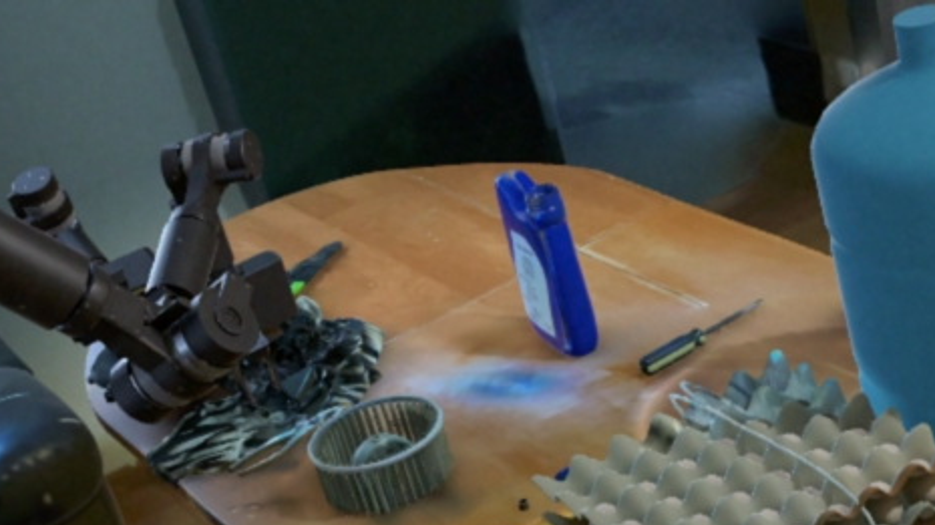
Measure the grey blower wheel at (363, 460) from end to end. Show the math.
Physical span ~ 14.4 cm
Edges: (318, 474), (446, 435)
Apparent span = sqrt((446 - 318)**2 + (474 - 435)**2) = 134 px
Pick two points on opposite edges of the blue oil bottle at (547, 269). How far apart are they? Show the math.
Physical span ~ 22.1 cm
Edges: (520, 171), (572, 355)
Apparent span = sqrt((572 - 520)**2 + (355 - 171)**2) = 191 px
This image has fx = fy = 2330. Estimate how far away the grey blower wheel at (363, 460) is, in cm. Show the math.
Depth = focal length * physical span / apparent span = 2330 * 14.4 / 134 = 250.4 cm
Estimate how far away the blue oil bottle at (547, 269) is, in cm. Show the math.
Depth = focal length * physical span / apparent span = 2330 * 22.1 / 191 = 269.6 cm
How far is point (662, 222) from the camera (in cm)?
297.6
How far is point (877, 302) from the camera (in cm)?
220.6
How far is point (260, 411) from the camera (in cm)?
275.4
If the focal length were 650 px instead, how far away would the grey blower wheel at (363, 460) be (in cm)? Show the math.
Depth = focal length * physical span / apparent span = 650 * 14.4 / 134 = 69.9 cm
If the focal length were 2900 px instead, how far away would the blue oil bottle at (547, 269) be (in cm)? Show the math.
Depth = focal length * physical span / apparent span = 2900 * 22.1 / 191 = 335.5 cm
